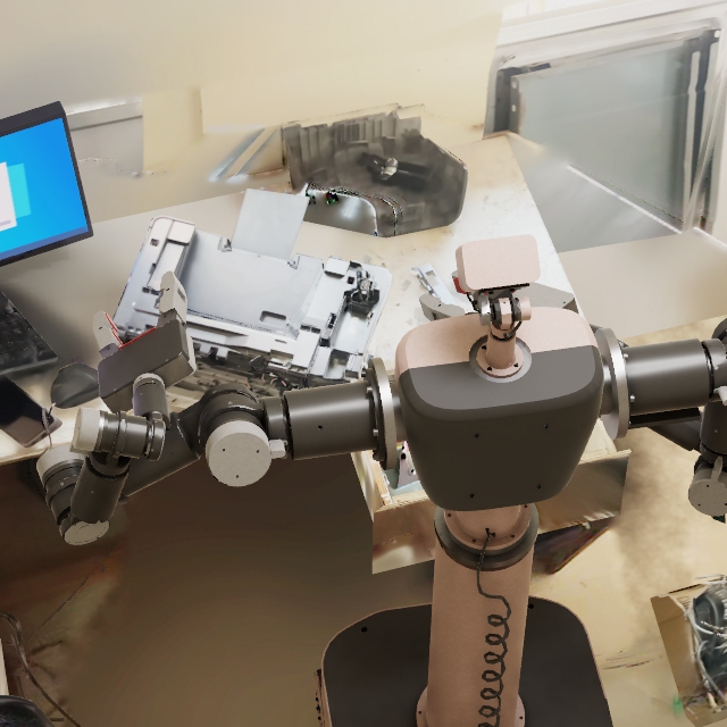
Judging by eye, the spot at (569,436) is 13 feet from the camera.
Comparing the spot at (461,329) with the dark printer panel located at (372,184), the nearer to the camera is the spot at (461,329).
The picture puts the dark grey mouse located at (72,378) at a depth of 15 feet.
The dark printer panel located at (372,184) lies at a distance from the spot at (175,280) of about 2 feet.
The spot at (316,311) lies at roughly 14 feet from the camera.
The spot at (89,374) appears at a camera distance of 15 feet.
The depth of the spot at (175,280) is 14 feet.
